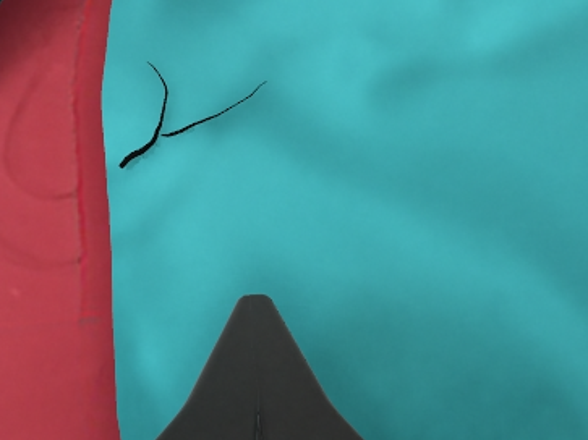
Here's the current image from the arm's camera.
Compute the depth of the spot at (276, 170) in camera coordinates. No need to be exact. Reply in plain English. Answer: It's roughly 13cm from the lens.
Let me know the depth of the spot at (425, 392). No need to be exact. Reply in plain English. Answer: Depth: 12cm.
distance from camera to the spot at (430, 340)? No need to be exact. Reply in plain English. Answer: I'd say 12cm.
